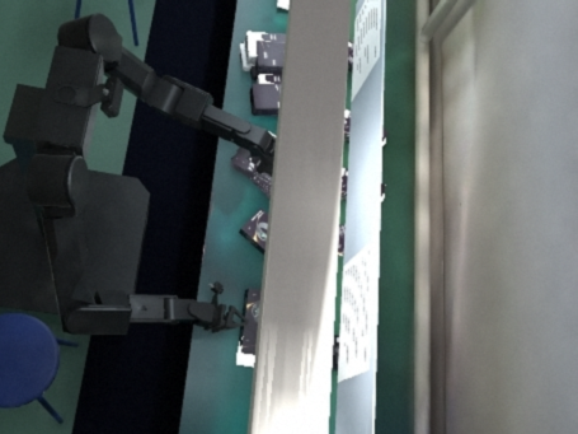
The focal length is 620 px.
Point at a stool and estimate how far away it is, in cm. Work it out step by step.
Location: (29, 348)
Edge pixels: (7, 408), (26, 314)
Apparent size = sqrt((26 - 7)^2 + (408 - 314)^2) = 96 px
True size ≈ 30.6 cm
Depth = focal length * true size / apparent size = 620 * 30.6 / 96 = 197.6 cm
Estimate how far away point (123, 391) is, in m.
2.49
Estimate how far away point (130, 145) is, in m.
2.86
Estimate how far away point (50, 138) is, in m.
1.41
